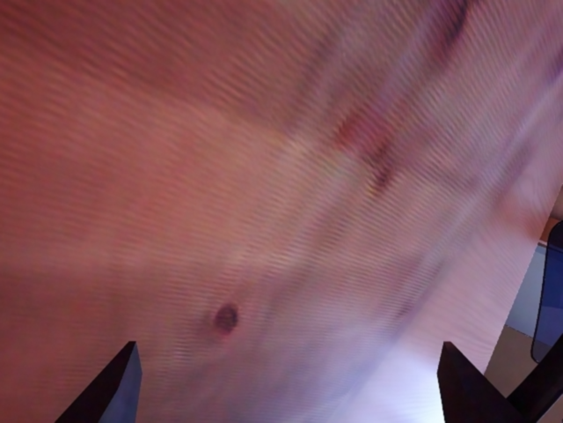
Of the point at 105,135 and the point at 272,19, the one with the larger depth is the point at 272,19.
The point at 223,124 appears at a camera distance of one hundred seventy-five millimetres.
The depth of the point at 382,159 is two hundred sixty-seven millimetres.
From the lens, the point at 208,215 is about one hundred eighty-five millimetres away.
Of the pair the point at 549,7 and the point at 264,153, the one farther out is the point at 549,7.
